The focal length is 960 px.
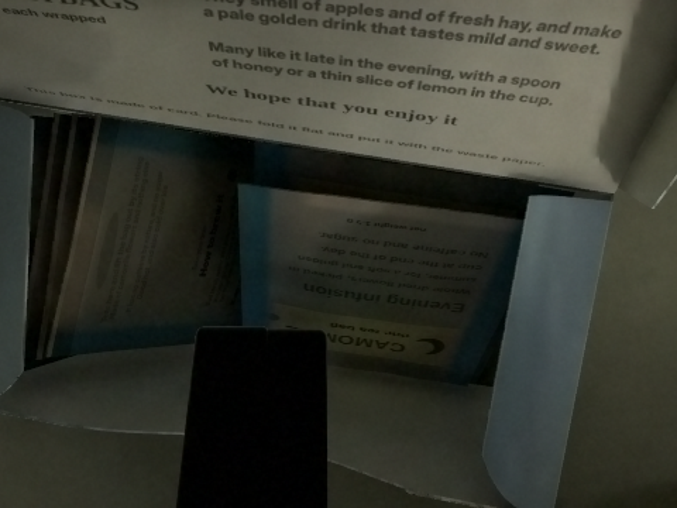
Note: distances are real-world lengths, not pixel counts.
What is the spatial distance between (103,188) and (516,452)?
4.08 inches

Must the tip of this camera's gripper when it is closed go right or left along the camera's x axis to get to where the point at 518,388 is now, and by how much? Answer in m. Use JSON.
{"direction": "right", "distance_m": 0.043}

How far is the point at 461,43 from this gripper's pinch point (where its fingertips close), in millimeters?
77

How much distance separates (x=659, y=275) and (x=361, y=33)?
6.00 inches

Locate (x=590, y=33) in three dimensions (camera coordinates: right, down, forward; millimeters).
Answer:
(39, -34, 150)

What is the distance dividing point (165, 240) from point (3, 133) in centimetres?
5.5

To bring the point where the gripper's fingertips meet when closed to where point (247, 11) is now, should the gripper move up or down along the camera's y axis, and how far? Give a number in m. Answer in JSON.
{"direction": "up", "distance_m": 0.052}

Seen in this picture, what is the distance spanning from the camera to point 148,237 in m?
0.223

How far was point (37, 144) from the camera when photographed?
0.205 metres

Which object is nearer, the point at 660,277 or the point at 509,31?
the point at 509,31

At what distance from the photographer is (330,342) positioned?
26.0 centimetres

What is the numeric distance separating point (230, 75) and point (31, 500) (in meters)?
0.174

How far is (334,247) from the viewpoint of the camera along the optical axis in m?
0.223

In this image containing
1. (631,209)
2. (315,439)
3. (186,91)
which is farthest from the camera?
(631,209)

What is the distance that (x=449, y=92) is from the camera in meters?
0.165

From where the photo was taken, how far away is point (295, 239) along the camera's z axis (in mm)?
223

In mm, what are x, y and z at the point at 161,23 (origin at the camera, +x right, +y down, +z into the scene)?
(-28, -37, 152)

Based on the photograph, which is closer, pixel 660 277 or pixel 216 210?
pixel 216 210

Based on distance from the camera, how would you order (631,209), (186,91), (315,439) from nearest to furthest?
1. (315,439)
2. (186,91)
3. (631,209)

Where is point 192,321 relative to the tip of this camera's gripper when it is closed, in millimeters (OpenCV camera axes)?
(-30, 2, 148)

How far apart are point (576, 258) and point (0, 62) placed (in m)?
0.113

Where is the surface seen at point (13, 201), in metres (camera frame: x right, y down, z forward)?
(-0.063, -0.010, 0.183)

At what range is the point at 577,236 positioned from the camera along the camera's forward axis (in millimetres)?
185

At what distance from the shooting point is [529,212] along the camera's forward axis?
183mm

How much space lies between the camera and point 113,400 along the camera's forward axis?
0.701ft

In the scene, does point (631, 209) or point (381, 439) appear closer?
point (381, 439)
